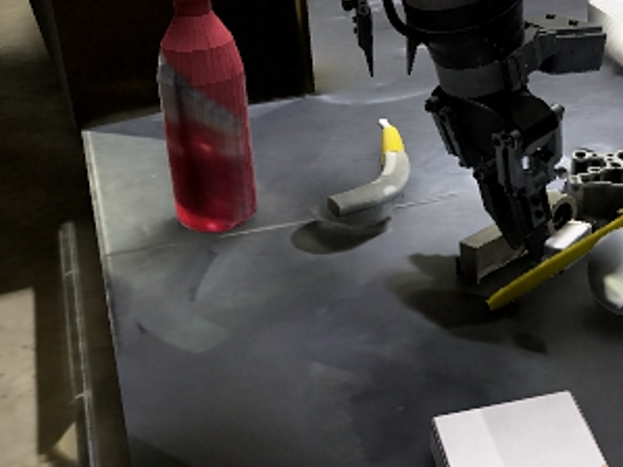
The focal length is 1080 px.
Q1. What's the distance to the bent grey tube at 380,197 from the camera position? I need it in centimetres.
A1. 88.6 cm

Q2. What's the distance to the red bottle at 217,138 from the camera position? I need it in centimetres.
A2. 83.1 cm

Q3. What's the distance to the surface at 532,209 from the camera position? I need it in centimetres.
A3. 68.6 cm

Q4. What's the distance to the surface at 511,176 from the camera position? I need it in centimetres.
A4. 65.3 cm

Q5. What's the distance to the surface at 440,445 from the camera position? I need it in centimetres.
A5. 57.0 cm

